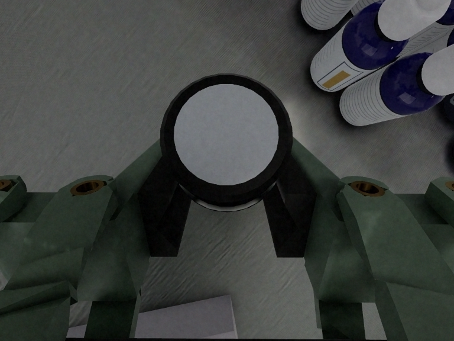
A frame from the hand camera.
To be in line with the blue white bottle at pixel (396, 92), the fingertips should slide 92 mm to the right.
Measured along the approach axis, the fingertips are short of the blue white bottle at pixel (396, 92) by 35 mm.
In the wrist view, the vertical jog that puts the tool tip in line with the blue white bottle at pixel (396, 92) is 23 mm up.
